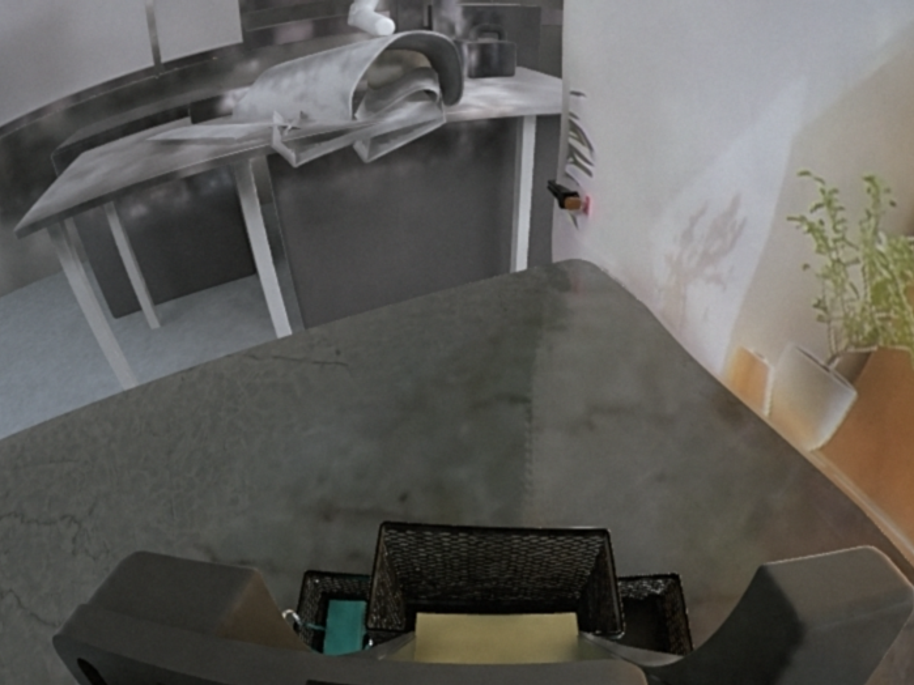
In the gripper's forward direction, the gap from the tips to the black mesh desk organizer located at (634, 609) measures 9.9 cm.
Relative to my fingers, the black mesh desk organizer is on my right.
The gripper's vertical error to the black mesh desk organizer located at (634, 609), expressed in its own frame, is 9.6 cm down.
